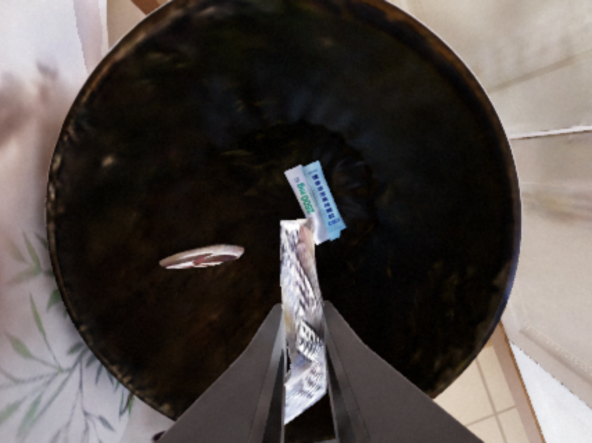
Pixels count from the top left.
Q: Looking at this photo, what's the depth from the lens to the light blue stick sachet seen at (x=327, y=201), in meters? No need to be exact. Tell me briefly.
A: Looks like 0.35 meters.
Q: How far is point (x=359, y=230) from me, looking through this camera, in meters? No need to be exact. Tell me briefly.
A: Roughly 0.35 meters from the viewpoint.
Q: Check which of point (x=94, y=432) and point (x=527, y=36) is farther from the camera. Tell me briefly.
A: Point (x=527, y=36) is farther.
